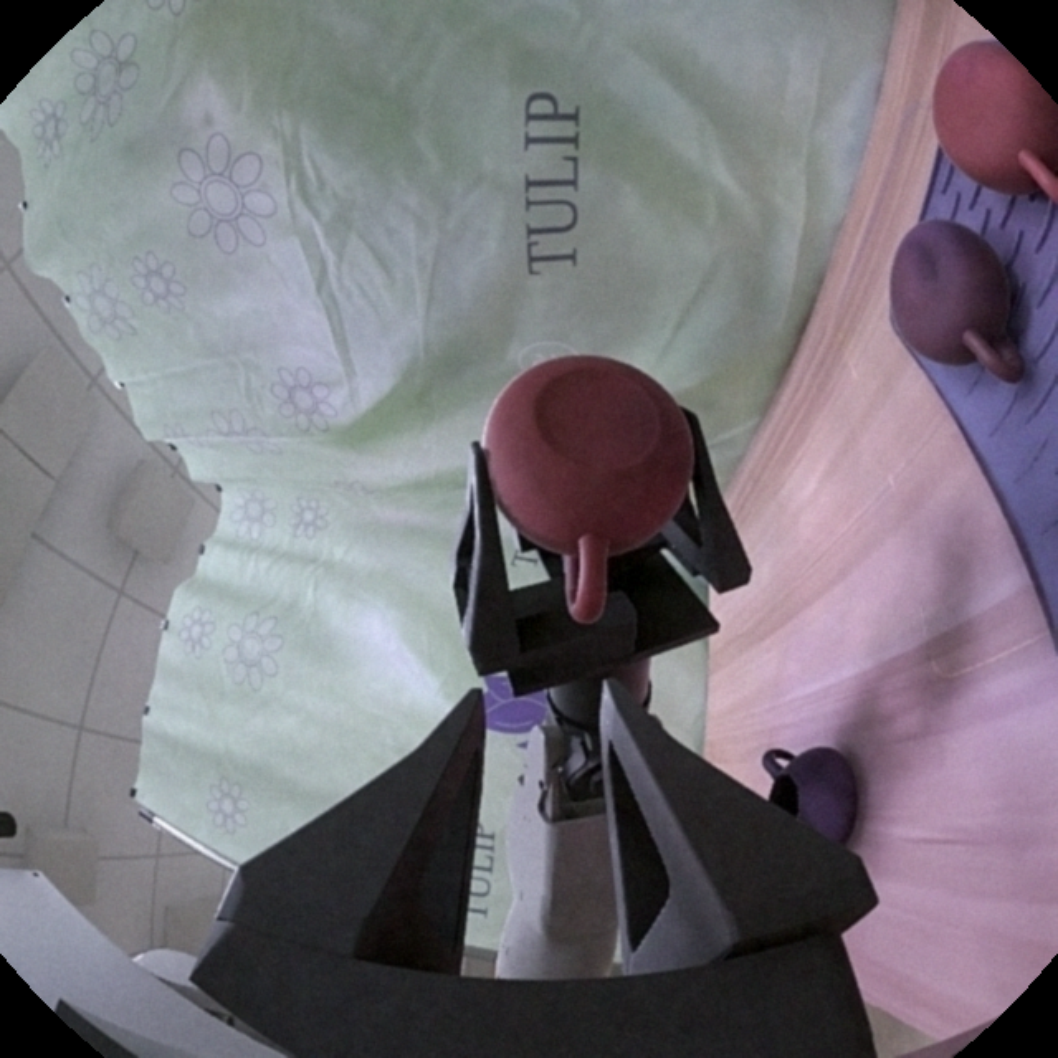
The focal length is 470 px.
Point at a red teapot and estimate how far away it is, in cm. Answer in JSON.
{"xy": [569, 417], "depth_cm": 15.7}
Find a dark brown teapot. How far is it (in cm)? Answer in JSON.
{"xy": [953, 314], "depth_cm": 13.7}
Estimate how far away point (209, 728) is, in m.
0.691
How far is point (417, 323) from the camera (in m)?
0.456
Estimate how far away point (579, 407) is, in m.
0.158
